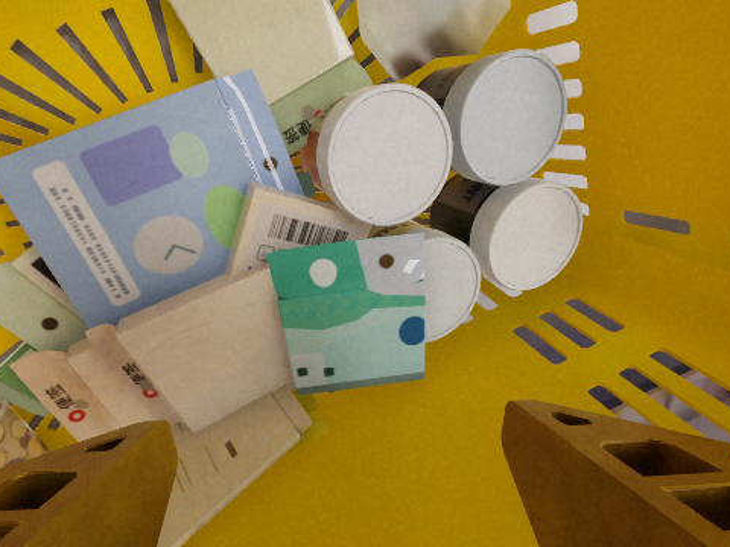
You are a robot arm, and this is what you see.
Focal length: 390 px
Depth estimate for point x=204, y=246, please.
Answer:
16.5cm
Depth estimate for point x=365, y=511, please.
Answer:
15.5cm
Depth estimate for the light blue illustrated package at x=113, y=256, please.
Answer:
15.5cm
Depth estimate for the green card package at x=355, y=316, please.
Answer:
16.8cm
Depth estimate for point x=694, y=99, please.
Answer:
15.8cm
Depth estimate for point x=601, y=350, please.
Answer:
18.6cm
Not the pixel distance, the real one: how far is the green card package at x=355, y=316 from the light blue illustrated package at x=113, y=256?
Answer:
10.4cm
